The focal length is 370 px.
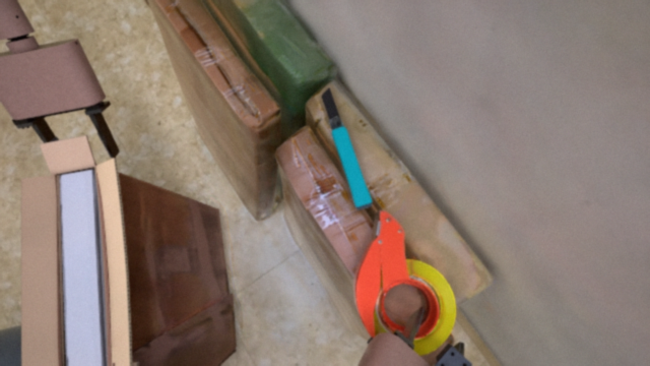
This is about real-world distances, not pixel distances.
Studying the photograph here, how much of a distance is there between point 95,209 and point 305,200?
34.4 centimetres

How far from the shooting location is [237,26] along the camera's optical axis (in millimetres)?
686

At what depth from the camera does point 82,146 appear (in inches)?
23.88

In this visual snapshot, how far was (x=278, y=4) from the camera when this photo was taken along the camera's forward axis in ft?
2.102

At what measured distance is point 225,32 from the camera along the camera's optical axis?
2.467 ft

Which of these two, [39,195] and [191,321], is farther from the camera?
[191,321]

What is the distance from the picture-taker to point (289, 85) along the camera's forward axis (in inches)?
24.29

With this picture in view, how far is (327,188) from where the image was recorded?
0.588 meters

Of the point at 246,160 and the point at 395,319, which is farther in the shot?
the point at 246,160

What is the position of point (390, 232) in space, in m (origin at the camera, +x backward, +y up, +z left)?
(-0.513, -0.069, -0.092)

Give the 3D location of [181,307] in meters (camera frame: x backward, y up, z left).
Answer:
(-0.821, -0.278, 0.322)

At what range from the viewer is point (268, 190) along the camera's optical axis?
3.185 ft

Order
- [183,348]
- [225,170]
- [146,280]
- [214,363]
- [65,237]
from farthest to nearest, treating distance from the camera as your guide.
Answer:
1. [225,170]
2. [214,363]
3. [183,348]
4. [146,280]
5. [65,237]

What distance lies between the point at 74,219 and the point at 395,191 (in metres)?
0.522

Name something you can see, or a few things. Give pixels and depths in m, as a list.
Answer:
- blue utility knife (349,157): 0.584 m
- open cardboard box (179,285): 0.831 m
- orange tape dispenser (378,270): 0.505 m
- white inner box (81,188): 0.606 m
- brown taped box (223,86): 0.637 m

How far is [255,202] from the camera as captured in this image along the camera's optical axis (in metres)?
1.037

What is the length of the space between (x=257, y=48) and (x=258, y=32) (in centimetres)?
3.4

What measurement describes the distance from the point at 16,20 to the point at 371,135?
0.543 m
